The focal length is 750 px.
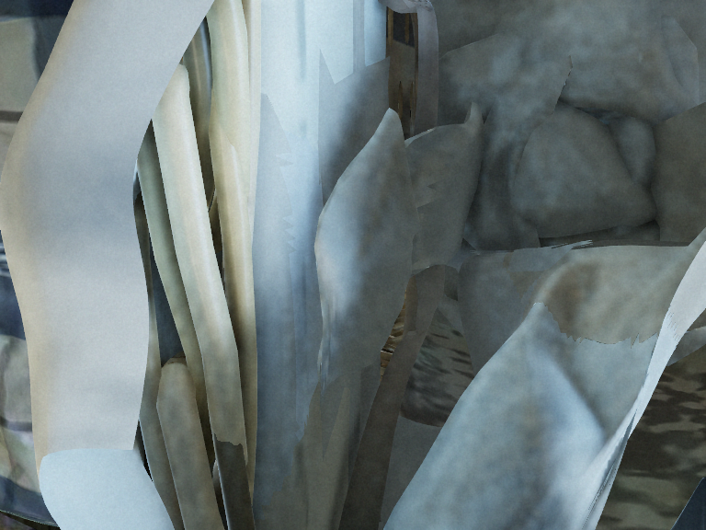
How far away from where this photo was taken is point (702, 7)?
1.065ft

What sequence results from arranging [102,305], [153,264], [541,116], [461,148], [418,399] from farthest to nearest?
[418,399] → [541,116] → [461,148] → [153,264] → [102,305]

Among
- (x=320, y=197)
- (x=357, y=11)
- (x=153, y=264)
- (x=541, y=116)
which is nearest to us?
(x=153, y=264)

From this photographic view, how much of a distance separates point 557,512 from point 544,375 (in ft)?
0.072

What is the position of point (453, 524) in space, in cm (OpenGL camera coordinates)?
(1.2, -3.2, -9.3)

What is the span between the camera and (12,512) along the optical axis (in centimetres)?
70.4

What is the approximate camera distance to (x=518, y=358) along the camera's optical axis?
11.6 cm

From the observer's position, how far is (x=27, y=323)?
2.46 inches

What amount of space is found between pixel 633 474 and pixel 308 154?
0.267m

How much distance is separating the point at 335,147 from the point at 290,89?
4.0 centimetres

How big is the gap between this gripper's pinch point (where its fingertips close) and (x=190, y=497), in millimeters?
42

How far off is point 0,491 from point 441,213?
59.7 cm

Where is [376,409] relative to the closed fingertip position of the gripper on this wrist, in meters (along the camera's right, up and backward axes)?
(0.010, -0.026, -0.147)

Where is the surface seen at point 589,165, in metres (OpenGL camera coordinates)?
(0.091, 0.038, -0.288)

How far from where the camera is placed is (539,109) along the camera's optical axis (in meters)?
0.285

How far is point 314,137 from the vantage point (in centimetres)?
15.6

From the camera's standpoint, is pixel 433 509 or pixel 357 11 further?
pixel 357 11

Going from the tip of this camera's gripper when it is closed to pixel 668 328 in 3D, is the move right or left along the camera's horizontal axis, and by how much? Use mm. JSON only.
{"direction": "right", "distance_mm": 53}

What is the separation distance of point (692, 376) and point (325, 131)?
364mm

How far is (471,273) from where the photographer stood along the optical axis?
0.979ft

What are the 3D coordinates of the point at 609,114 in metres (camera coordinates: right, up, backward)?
(0.099, 0.058, -0.290)

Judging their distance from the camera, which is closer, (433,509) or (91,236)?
(91,236)

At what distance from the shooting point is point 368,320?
0.552ft

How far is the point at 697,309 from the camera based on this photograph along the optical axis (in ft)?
0.411

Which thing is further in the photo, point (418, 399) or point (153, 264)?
point (418, 399)

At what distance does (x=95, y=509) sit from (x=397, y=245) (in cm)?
12.8

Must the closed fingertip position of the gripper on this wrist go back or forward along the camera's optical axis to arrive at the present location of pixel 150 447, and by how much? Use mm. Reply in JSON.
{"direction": "forward", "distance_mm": 27}
